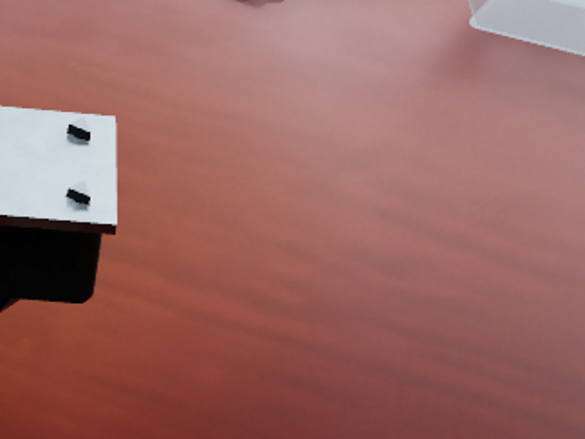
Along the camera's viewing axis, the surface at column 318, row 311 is 522 millimetres out.
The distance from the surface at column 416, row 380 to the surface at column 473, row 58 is 92 millimetres.
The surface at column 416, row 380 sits 501 millimetres from the camera.
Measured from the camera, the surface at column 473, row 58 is 568 millimetres away.
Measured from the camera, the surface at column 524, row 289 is 511 millimetres away.
